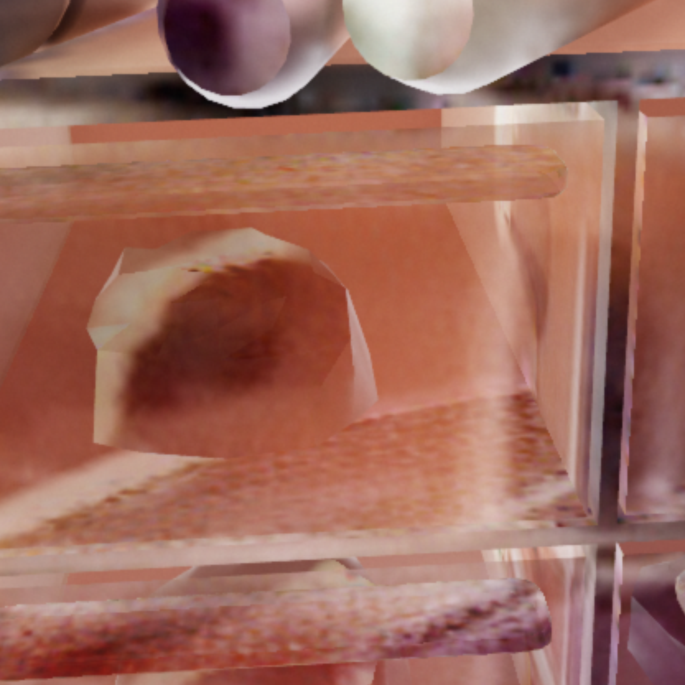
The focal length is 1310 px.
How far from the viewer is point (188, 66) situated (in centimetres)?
7.5

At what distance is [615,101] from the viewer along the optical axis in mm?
96

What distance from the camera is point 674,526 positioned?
0.360 ft

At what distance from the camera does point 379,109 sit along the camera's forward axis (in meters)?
0.095

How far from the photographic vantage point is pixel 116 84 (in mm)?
93

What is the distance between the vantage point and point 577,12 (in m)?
0.083

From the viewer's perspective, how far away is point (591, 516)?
11.1 centimetres

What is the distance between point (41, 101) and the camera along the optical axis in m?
0.093
